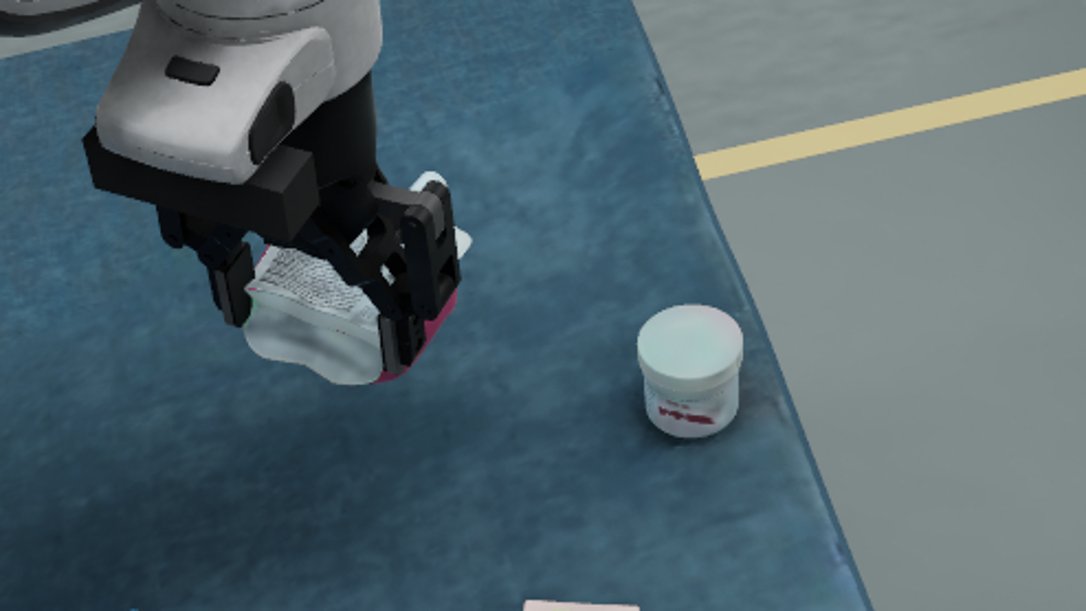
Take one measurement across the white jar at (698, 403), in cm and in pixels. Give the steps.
Real size ≈ 4.7 cm
Opposite edges: (646, 405), (738, 402)
Size in pixels = √((738 - 646)² + (405 - 402)²) = 92 px
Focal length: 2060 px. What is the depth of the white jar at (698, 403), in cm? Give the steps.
Distance from the camera = focal length × real size / size in pixels = 2060 × 4.7 / 92 = 105.2 cm
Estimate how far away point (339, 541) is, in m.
1.053
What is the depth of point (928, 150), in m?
2.293
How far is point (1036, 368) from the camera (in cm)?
206.6
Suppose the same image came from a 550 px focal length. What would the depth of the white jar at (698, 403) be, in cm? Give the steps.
Distance from the camera = focal length × real size / size in pixels = 550 × 4.7 / 92 = 28.1 cm
